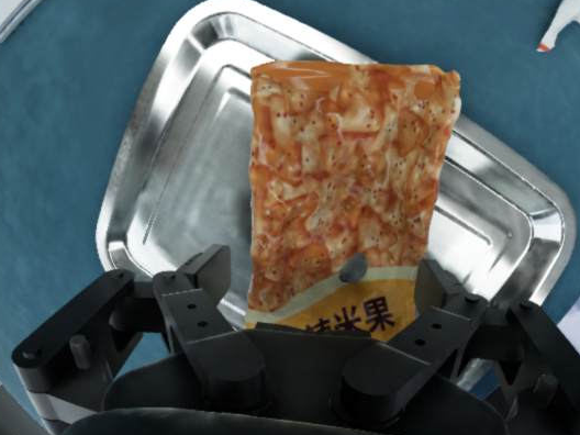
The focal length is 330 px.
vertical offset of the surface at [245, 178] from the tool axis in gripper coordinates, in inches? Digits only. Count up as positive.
1.6
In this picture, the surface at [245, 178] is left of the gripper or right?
left
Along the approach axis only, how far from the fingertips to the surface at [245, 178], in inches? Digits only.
0.7
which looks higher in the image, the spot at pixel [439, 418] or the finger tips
the finger tips
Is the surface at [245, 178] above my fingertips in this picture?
yes
